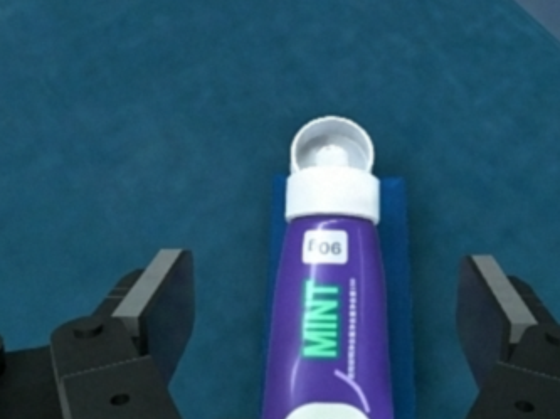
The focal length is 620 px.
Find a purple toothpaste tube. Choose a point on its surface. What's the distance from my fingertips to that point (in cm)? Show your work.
Where the fingertips would meet: at (326, 289), depth: about 15.3 cm
Purple toothpaste tube: at (316, 265), depth: about 19.5 cm
Forward = object depth - fingertip depth = 19.5 - 15.3 = 4.2 cm
Right of the fingertips: about -0.4 cm
Down from the fingertips: about 0.1 cm
Total distance = sqrt(forward^2 + right^2 + down^2) = sqrt(4.2^2 + (-0.4)^2 + 0.1^2) = 4.2 cm
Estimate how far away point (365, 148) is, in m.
0.250
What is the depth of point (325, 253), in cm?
19.6
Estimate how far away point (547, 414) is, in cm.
7.9
